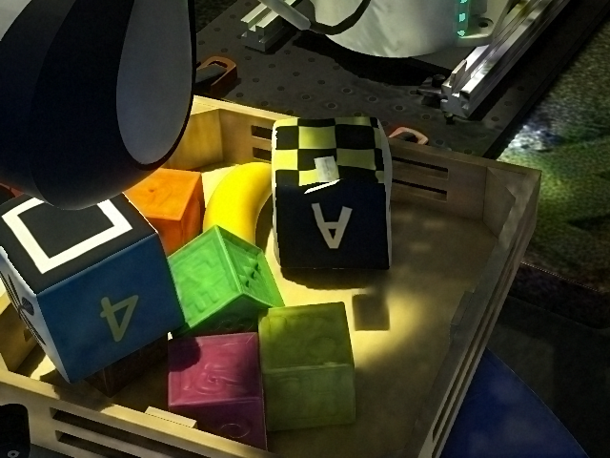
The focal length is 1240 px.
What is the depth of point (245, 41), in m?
1.115
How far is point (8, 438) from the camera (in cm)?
58.4
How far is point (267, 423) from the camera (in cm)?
73.9
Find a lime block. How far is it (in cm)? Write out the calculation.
Location: (308, 383)
Edge pixels: (302, 305), (313, 427)
Size in the image = sqrt((313 - 302)^2 + (427 - 305)^2) = 122 px
True size ≈ 7.3 cm
Depth = focal length * true size / size in the image = 1240 * 7.3 / 122 = 74.2 cm
